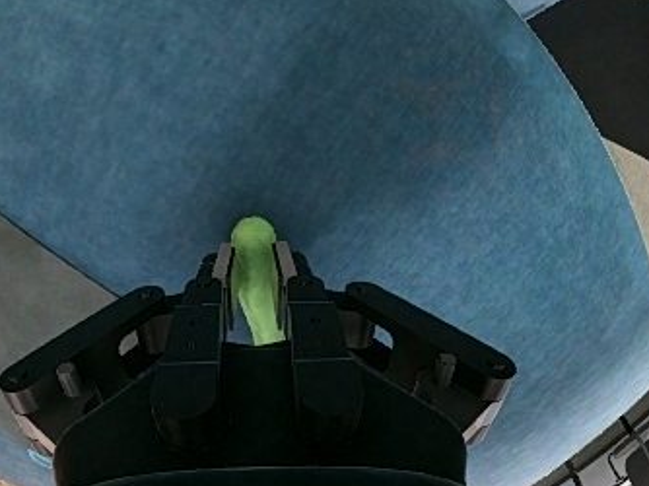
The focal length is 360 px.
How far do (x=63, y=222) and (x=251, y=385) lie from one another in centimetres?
13.9

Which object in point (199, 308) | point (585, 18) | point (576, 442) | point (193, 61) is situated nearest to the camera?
point (199, 308)

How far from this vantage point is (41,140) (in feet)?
0.402

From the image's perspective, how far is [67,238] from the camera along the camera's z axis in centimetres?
14.8

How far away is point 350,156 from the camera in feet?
0.513

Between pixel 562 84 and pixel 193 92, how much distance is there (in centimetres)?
18.1

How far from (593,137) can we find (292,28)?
0.586 feet

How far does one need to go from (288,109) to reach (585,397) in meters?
0.482

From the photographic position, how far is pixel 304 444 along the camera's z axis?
2.27 inches

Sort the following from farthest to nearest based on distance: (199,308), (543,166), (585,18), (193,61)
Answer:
(585,18), (543,166), (193,61), (199,308)

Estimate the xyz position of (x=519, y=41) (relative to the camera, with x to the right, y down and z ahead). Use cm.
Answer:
(9.5, -9.6, 13.9)

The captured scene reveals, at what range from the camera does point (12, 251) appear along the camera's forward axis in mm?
141

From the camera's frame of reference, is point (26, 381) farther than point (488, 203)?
No

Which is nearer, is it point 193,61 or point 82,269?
point 193,61

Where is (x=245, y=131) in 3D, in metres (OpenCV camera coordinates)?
(-0.031, -0.046, 0.143)

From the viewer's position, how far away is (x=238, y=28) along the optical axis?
0.396ft

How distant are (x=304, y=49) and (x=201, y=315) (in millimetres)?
108

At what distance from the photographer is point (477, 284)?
210 millimetres

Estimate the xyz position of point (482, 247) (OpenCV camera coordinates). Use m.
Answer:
(0.091, 0.001, 0.196)

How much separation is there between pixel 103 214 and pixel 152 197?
27 mm

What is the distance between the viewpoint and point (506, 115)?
15.8 cm

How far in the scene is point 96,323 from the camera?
83 mm

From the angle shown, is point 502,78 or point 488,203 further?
point 488,203
